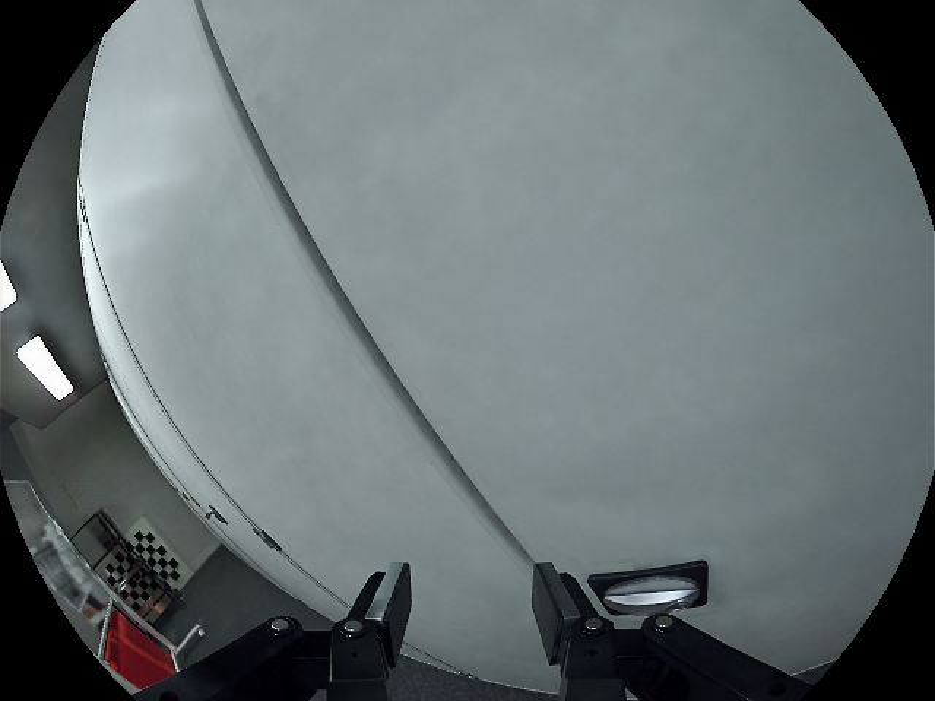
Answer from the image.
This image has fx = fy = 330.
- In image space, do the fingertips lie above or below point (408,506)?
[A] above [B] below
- B
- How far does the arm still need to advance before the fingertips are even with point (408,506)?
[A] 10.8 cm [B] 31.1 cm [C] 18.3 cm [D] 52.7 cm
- A
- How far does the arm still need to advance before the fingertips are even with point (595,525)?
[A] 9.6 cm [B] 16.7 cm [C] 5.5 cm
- C
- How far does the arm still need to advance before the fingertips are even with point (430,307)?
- 1.5 cm
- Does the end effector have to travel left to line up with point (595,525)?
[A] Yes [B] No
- B
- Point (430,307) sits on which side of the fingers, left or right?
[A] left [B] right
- A
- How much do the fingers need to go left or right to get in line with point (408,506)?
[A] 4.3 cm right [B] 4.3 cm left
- B
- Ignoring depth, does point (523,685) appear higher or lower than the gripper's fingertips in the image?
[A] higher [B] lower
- B
